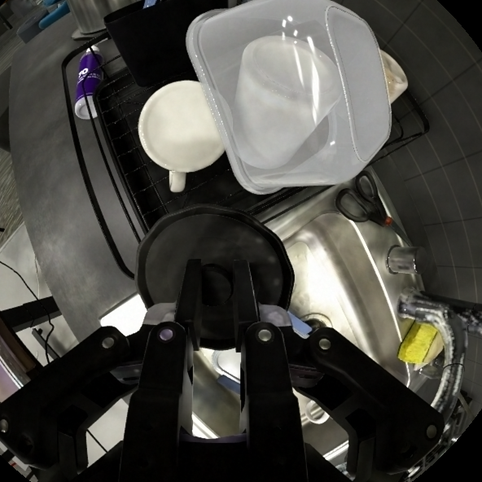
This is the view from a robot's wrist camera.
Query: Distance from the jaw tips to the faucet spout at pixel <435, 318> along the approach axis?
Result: 18 millimetres
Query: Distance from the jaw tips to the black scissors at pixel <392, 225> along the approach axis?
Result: 165 millimetres
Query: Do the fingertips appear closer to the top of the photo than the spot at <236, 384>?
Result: yes
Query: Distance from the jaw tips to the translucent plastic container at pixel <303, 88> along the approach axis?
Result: 37 millimetres
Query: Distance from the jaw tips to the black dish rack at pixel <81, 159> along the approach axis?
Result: 85 millimetres
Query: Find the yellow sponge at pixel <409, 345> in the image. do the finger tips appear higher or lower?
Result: higher
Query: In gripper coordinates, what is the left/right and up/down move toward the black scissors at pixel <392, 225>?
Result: right by 279 millimetres and down by 56 millimetres
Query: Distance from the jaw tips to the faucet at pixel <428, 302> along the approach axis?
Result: 50 millimetres
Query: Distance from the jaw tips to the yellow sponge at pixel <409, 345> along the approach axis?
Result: 36 millimetres
